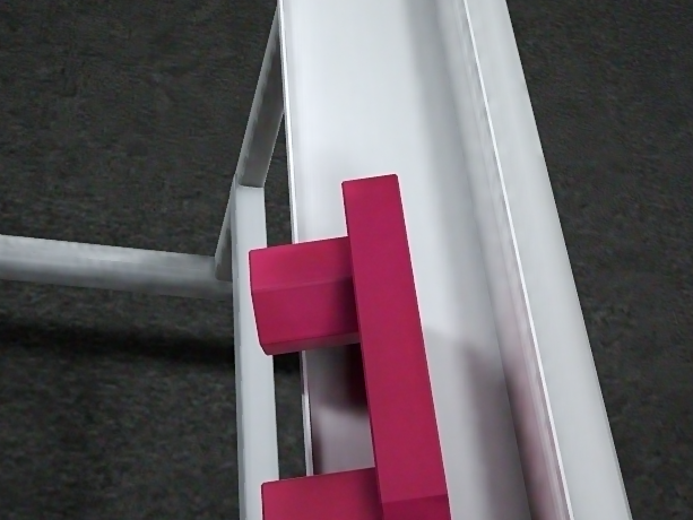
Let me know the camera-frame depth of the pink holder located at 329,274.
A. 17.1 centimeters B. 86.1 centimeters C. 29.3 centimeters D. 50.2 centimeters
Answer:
D
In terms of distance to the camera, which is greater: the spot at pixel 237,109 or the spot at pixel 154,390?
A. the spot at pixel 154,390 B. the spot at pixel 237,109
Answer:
B
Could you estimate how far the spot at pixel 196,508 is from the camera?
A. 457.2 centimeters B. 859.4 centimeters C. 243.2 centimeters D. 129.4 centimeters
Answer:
D
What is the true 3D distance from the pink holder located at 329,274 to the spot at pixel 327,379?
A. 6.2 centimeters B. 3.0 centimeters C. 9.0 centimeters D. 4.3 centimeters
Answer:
D
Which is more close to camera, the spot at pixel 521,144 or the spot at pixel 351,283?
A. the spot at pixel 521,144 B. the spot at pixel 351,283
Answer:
B
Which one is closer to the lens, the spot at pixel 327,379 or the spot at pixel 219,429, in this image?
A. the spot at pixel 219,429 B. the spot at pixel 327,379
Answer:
B
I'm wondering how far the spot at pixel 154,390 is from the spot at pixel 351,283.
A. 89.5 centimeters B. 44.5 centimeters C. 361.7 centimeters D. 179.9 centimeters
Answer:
A
